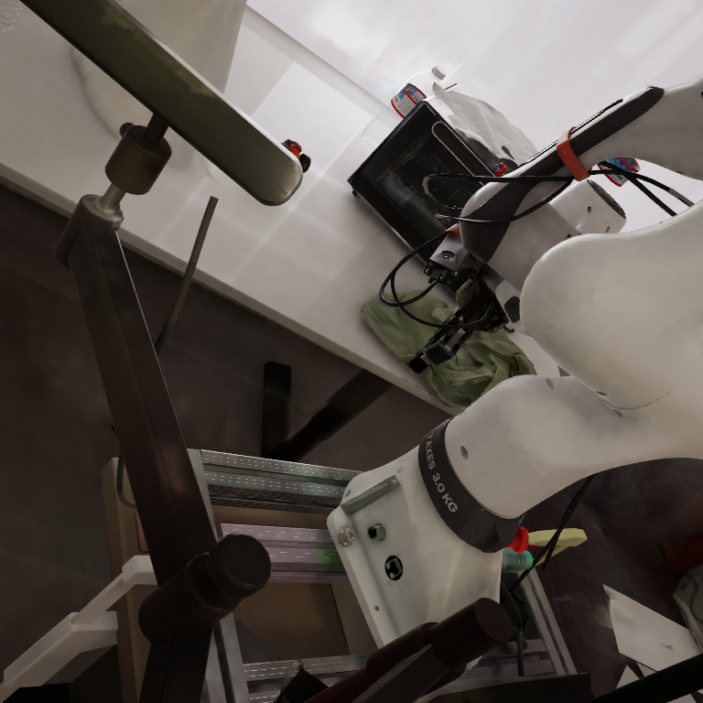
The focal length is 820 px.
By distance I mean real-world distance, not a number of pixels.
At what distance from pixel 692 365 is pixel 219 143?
422 millimetres

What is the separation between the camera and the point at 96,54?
392 mm

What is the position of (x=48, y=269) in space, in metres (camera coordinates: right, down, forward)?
(-0.694, -0.188, 1.890)

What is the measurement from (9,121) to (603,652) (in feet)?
4.710

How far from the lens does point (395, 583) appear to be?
0.780 m

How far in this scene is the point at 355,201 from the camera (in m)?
1.394

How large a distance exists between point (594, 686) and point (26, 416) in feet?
3.997

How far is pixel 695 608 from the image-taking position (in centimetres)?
184.6

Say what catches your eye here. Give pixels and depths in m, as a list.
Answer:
- paper towel [475,124]: 1.368 m

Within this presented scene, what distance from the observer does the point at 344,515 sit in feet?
2.699

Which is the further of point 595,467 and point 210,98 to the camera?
point 595,467

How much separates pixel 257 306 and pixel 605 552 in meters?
1.192

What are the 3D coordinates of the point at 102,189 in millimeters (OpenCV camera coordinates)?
(-301, -196, 997)

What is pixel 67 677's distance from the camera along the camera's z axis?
1.387m

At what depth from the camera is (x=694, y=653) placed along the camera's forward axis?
1827 millimetres

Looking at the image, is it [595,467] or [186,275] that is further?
[595,467]

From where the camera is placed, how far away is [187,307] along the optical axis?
2.116m

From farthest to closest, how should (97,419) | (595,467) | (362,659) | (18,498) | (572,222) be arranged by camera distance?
(97,419) → (18,498) → (572,222) → (362,659) → (595,467)
